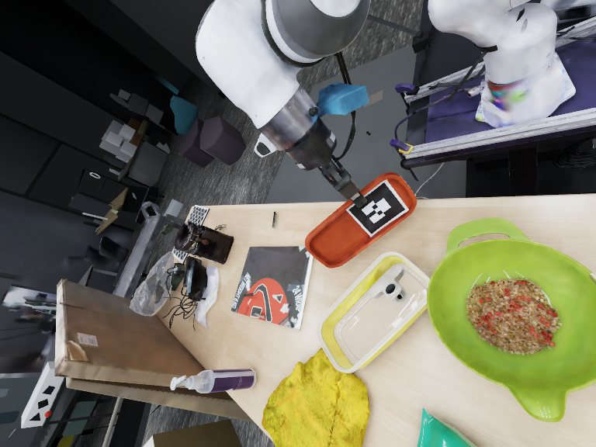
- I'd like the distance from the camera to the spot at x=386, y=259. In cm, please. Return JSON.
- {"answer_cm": 48}
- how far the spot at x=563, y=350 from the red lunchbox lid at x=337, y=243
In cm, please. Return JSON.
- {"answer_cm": 35}
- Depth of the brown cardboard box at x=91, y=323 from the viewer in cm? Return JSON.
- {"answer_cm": 73}
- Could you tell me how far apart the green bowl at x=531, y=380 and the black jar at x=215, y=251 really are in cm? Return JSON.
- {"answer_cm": 86}
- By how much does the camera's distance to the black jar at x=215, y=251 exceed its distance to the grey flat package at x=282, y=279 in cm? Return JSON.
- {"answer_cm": 21}
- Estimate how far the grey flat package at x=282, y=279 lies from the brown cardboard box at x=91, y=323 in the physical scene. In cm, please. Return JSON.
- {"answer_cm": 60}
